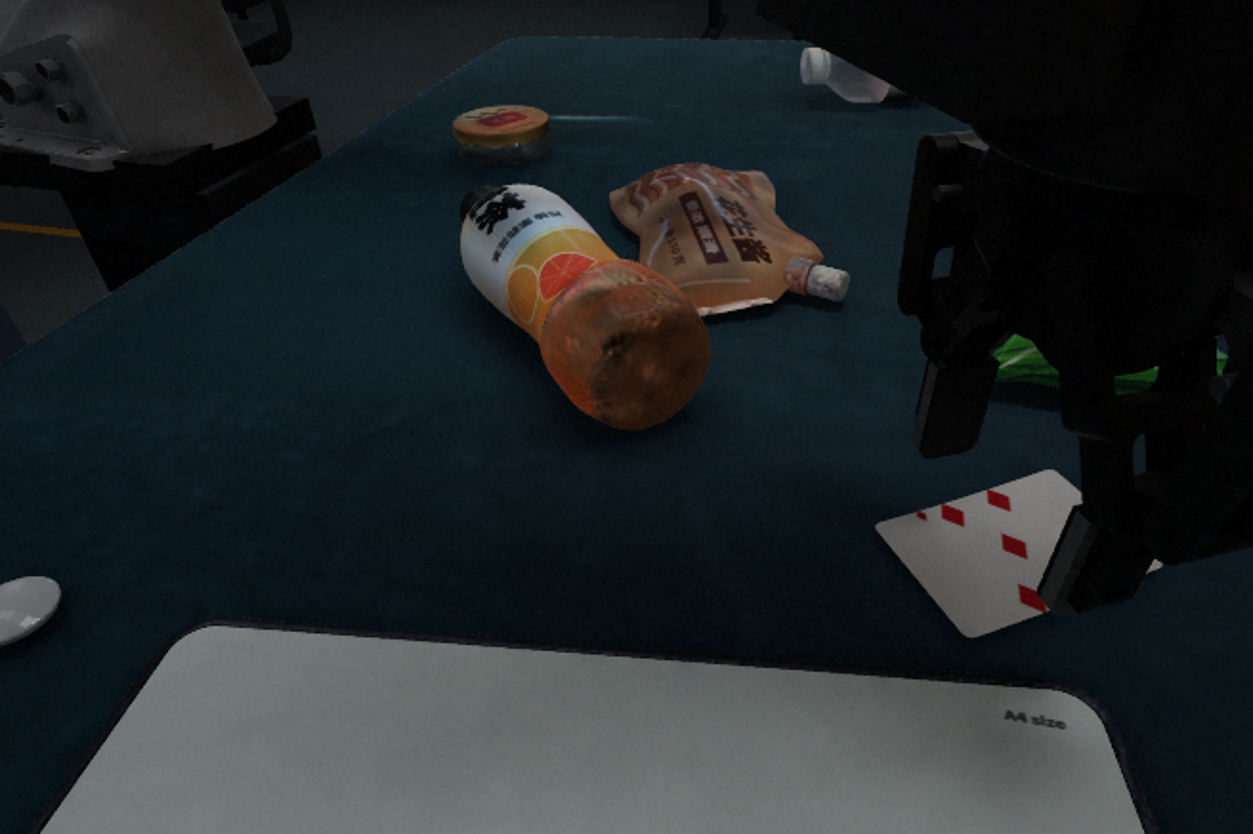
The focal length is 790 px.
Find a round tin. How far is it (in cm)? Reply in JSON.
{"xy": [476, 153], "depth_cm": 61.1}
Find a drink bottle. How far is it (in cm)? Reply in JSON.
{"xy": [604, 336], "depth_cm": 31.0}
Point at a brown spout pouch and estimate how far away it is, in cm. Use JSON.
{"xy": [740, 229], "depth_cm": 46.0}
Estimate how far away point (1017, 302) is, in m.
0.21
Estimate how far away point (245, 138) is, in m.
0.61
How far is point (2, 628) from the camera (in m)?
0.26
